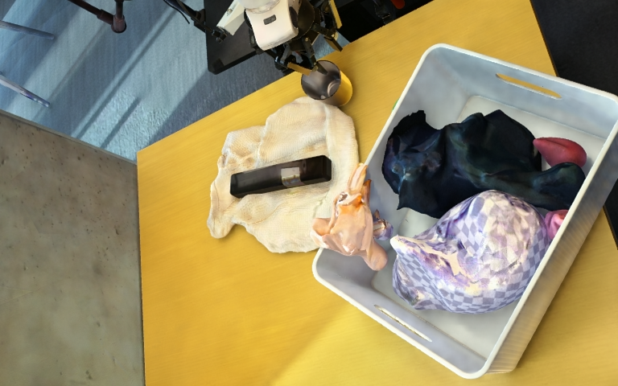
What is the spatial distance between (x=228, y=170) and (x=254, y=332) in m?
0.31

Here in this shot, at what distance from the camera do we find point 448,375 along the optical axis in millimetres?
928

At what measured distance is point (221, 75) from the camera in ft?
8.11

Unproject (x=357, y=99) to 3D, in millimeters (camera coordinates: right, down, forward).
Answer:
(90, -173, 1153)

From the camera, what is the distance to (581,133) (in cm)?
91.1

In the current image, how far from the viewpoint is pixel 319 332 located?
106.9cm

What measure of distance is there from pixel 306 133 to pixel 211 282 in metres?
0.35

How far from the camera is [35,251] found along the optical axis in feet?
3.79

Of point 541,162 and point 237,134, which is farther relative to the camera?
point 237,134

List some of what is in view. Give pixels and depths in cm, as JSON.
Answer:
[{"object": "peach cloth", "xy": [355, 223], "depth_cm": 89.8}, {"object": "purple checkered cloth", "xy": [481, 273], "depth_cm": 82.7}, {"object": "dark navy cloth", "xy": [436, 165], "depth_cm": 85.7}, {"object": "black box", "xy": [286, 176], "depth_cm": 114.3}]

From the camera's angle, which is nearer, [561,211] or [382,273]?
[561,211]

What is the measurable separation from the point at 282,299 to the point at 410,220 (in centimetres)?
27.9

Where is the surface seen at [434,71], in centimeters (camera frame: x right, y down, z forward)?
(18.7, -18.1, 93.2)

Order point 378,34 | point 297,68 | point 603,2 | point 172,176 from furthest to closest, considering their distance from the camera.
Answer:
point 603,2, point 172,176, point 378,34, point 297,68

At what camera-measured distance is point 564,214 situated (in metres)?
0.82

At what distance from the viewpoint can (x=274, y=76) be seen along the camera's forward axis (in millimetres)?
2309

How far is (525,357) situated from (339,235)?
31.0 cm

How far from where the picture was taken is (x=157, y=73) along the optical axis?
8.860 feet
